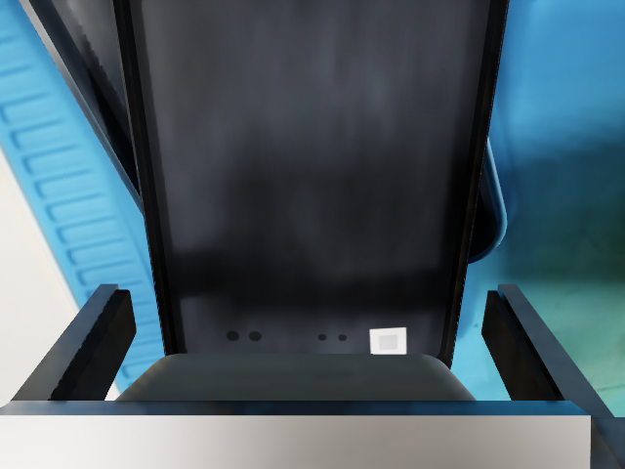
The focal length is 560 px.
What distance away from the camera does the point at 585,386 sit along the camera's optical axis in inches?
3.84

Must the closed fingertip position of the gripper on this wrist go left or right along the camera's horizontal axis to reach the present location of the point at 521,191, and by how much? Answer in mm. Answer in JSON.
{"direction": "right", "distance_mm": 55}

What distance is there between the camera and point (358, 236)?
0.136 m

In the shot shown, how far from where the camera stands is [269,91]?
0.119m

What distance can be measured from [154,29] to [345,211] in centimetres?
5.7

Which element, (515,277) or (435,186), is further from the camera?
(515,277)

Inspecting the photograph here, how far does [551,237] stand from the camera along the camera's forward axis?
15.0 centimetres

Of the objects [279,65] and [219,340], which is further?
[219,340]

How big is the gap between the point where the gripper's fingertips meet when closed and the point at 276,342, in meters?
0.025

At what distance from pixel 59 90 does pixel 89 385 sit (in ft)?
0.226

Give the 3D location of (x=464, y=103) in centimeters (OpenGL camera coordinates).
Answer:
(3.3, 2.8, -12.0)

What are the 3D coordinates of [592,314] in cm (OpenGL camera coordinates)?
(8.1, -2.3, -16.1)

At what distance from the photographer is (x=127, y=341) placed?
0.414 feet

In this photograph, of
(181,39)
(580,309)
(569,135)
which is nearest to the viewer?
(181,39)

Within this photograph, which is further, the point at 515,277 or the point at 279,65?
the point at 515,277

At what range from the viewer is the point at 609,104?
13.4 centimetres

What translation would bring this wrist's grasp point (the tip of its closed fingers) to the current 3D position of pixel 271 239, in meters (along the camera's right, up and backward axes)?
(-0.009, 0.017, -0.005)

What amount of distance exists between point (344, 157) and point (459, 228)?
0.033 m

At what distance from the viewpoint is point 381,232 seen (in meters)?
0.135

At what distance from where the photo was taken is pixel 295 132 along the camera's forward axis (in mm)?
123

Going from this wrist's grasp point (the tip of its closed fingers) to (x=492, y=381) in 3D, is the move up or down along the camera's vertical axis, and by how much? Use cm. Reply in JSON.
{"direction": "down", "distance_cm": 2.7}

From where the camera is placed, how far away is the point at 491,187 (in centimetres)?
13.2

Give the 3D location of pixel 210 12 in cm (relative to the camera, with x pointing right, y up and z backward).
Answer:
(-2.0, 4.5, -11.2)

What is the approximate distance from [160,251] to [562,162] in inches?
4.06

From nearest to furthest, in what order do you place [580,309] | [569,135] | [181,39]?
[181,39]
[569,135]
[580,309]

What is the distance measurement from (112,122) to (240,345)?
0.217 feet

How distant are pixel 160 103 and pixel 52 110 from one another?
1.22 inches
